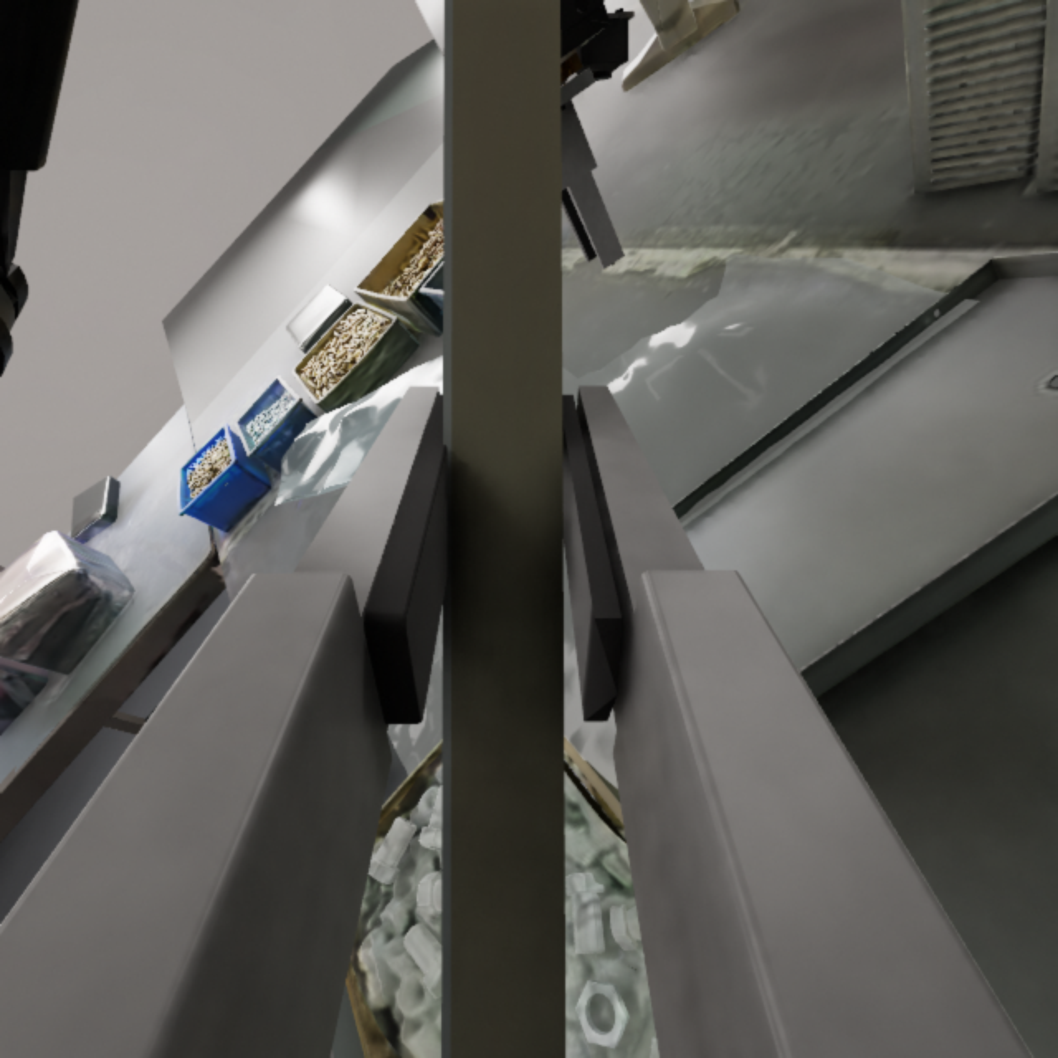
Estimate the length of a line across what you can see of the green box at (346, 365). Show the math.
Actual span ≈ 14.2 cm
Opposite edges: (312, 400), (396, 316)
Apparent span = sqrt((396 - 312)^2 + (400 - 316)^2) = 119 px
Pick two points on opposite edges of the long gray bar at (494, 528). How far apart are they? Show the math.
Actual span ≈ 1.3 cm
Opposite edges: (446, 528), (563, 528)
Apparent span = 563 - 446 = 117 px
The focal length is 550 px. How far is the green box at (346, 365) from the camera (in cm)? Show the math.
Distance from the camera = focal length * actual span / apparent span = 550 * 14.2 / 119 = 65.6 cm
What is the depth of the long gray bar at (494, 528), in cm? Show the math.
Distance from the camera = focal length * actual span / apparent span = 550 * 1.3 / 117 = 6.1 cm
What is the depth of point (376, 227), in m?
1.122
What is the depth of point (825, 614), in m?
0.206
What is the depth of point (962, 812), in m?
0.155
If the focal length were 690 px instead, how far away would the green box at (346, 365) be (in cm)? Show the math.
Distance from the camera = focal length * actual span / apparent span = 690 * 14.2 / 119 = 82.3 cm
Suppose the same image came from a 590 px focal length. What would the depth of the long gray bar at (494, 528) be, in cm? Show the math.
Distance from the camera = focal length * actual span / apparent span = 590 * 1.3 / 117 = 6.6 cm
